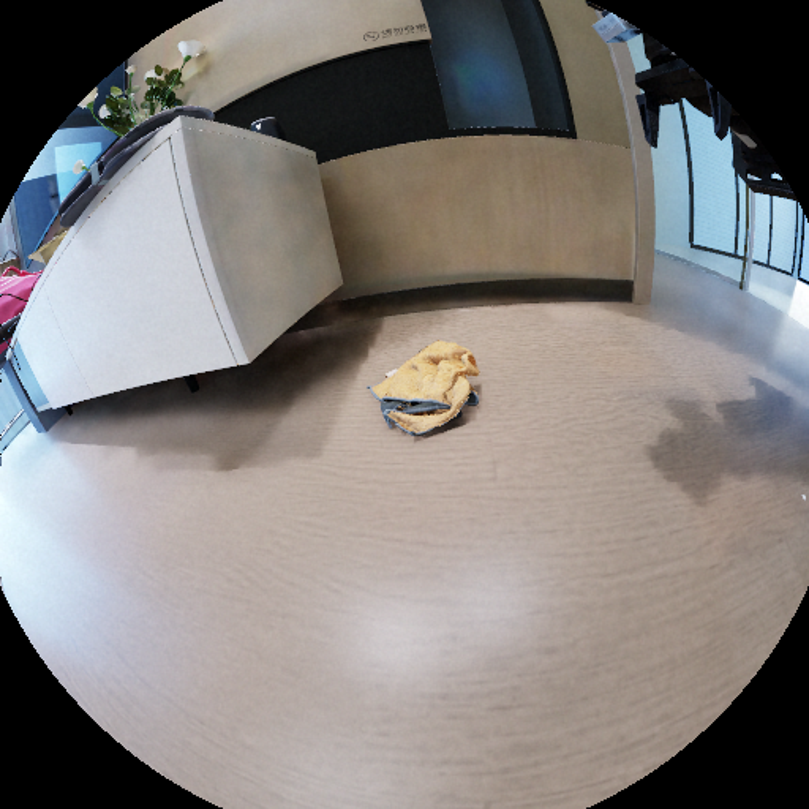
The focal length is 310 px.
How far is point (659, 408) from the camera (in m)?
0.28
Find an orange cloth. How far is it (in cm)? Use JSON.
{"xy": [433, 387], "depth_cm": 33.1}
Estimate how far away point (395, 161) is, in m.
0.48
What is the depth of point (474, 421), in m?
0.33
